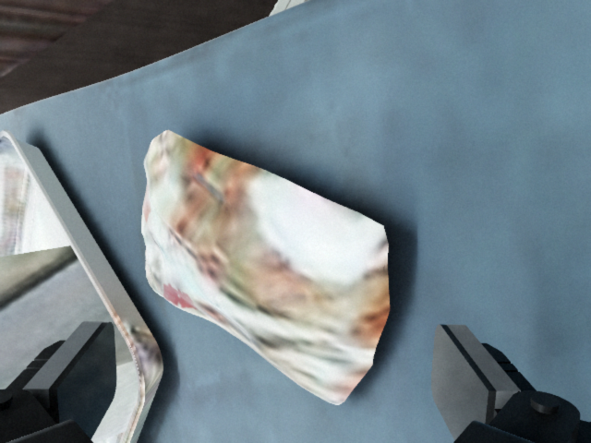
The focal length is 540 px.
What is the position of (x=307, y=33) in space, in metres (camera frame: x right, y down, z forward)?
(0.005, -0.076, 0.219)

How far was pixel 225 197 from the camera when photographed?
23.3 cm

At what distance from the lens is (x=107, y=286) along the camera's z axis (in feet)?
1.148

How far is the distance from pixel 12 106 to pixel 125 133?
30.47 inches

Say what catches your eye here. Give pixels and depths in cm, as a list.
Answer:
- snack bag [318,251]: 19.9 cm

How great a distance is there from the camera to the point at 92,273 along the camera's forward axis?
1.127 feet

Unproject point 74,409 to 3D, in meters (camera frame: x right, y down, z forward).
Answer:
(-0.047, 0.040, 0.116)

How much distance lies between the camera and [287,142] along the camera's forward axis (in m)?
0.236

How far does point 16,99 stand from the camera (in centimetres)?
97.0

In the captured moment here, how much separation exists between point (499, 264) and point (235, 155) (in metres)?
0.136

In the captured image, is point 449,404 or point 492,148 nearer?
point 449,404

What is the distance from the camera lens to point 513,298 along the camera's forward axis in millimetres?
173

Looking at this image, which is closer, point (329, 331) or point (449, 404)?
point (449, 404)

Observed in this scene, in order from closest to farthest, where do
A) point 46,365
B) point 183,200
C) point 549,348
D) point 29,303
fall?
point 46,365 → point 549,348 → point 183,200 → point 29,303

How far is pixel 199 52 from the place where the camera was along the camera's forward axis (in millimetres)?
271

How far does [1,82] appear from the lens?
925 mm

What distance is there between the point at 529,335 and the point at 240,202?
0.120 meters

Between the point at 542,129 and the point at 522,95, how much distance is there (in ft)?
0.039
